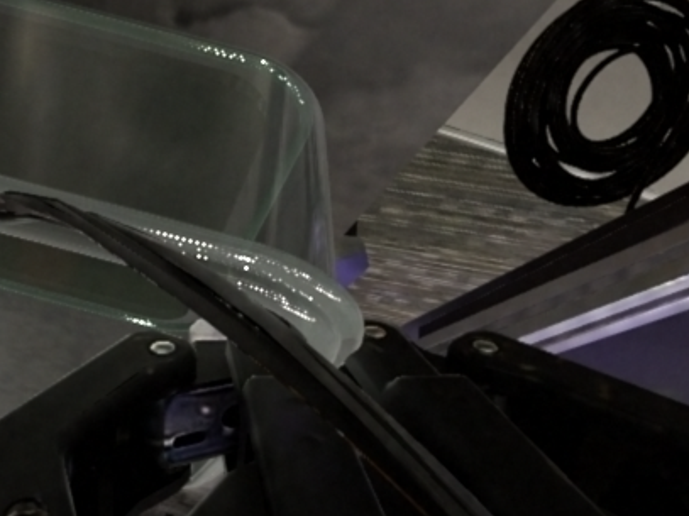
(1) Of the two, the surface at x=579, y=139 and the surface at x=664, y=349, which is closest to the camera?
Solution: The surface at x=664, y=349
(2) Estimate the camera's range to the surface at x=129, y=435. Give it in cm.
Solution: 12.2 centimeters
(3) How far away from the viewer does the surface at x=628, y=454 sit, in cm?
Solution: 11.9 centimeters
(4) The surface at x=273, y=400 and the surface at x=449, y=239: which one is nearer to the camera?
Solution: The surface at x=273, y=400
